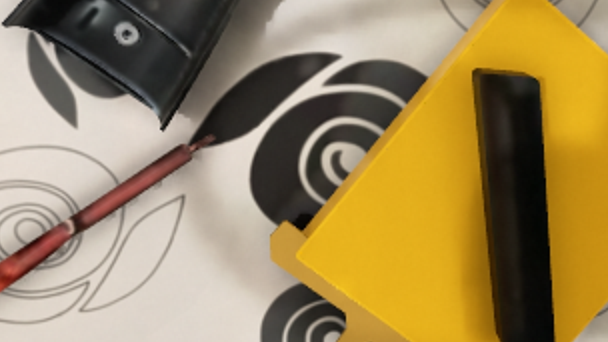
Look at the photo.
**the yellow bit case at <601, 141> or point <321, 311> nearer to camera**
The yellow bit case at <601, 141> is closer to the camera.

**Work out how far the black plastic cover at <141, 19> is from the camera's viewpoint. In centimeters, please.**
Roughly 22.3 centimeters.

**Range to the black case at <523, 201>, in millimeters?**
Its depth is about 220 millimeters.

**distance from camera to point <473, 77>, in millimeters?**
Maybe 217 millimeters.

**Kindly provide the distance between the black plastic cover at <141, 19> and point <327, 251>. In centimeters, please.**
Roughly 9.7 centimeters.

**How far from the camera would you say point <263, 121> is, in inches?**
Approximately 9.4 inches.

